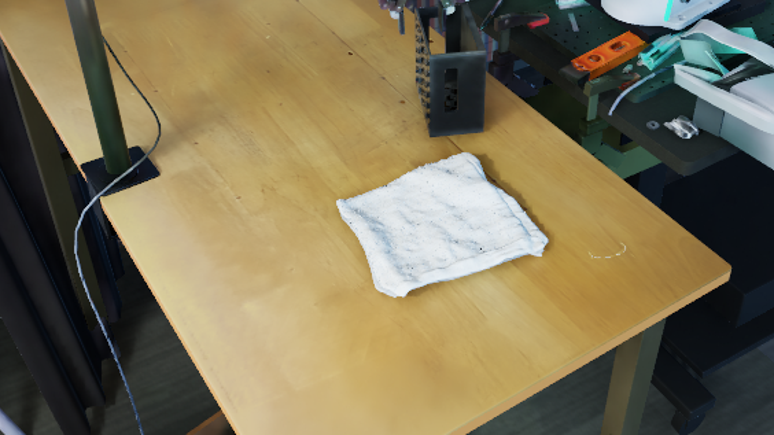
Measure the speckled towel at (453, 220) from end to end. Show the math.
Physical size ≈ 20.5 cm
Endpoints: (365, 249), (514, 200)
Apparent size = √((514 − 365)² + (249 − 200)²) = 157 px
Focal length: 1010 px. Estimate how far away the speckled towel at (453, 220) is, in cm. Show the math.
Depth = focal length × physical size ÷ apparent size = 1010 × 20.5 ÷ 157 = 131.9 cm
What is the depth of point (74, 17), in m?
1.206
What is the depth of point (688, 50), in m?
1.588
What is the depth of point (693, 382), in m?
2.022
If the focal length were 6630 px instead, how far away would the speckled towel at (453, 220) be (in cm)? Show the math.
Depth = focal length × physical size ÷ apparent size = 6630 × 20.5 ÷ 157 = 865.7 cm
